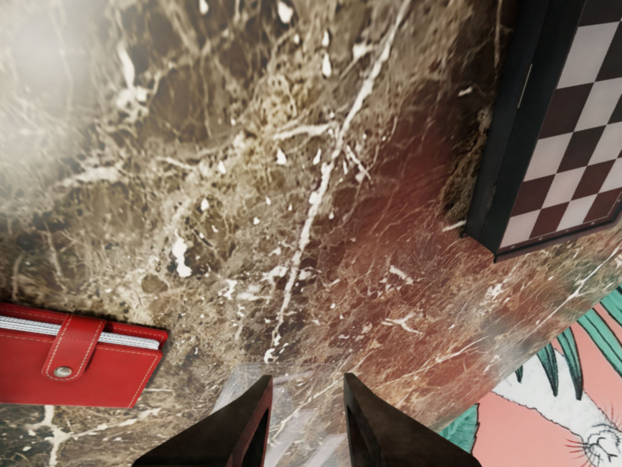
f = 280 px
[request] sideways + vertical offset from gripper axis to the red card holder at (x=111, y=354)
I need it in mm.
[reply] Shift 135 mm left and 13 mm down.
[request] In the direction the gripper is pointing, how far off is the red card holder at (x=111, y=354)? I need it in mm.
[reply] Approximately 50 mm.
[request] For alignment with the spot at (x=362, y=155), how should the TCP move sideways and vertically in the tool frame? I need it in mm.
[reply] Move 35 mm right and 120 mm up.
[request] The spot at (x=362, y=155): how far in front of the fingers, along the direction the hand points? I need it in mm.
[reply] 62 mm or so.
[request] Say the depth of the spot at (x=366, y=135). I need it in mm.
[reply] Close to 175 mm.
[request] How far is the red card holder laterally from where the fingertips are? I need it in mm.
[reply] For the red card holder: 135 mm left.
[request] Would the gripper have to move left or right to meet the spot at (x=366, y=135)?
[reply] I'm going with right.
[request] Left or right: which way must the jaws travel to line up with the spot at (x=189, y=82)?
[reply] My answer: left.
